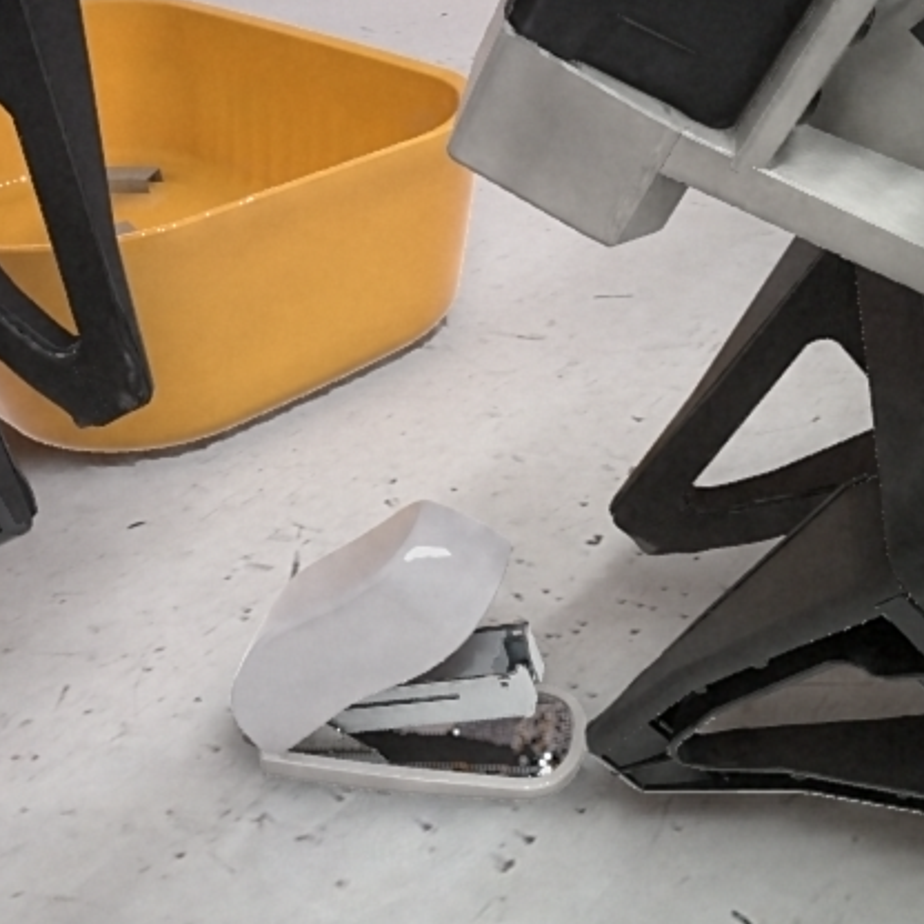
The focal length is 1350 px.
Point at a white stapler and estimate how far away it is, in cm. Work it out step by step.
Location: (367, 676)
Edge pixels: (337, 548), (444, 797)
Apparent size = √((444 - 337)² + (797 - 548)²) = 271 px
Physical size ≈ 4.9 cm
Distance = focal length · physical size / apparent size = 1350 · 4.9 / 271 = 24.4 cm
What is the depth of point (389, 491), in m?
0.337
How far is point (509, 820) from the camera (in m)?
0.244
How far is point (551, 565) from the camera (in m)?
0.308
